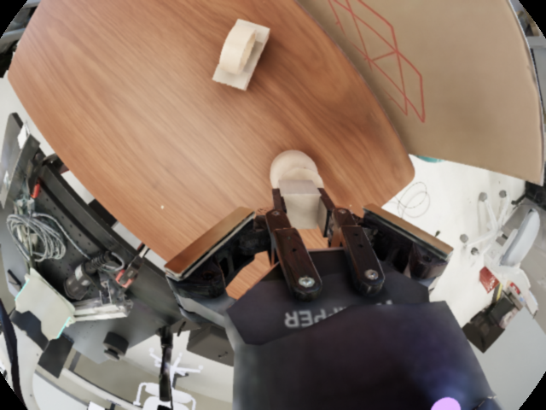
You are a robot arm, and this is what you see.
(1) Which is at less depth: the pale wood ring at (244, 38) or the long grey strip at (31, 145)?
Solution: pale wood ring
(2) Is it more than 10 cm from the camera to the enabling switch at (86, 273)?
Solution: yes
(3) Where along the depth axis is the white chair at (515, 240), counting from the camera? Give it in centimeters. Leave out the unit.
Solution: 79.0
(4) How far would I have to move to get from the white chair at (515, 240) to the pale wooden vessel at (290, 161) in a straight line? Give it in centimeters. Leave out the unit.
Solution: 170.3
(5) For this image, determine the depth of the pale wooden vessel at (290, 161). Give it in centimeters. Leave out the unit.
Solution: 19.8
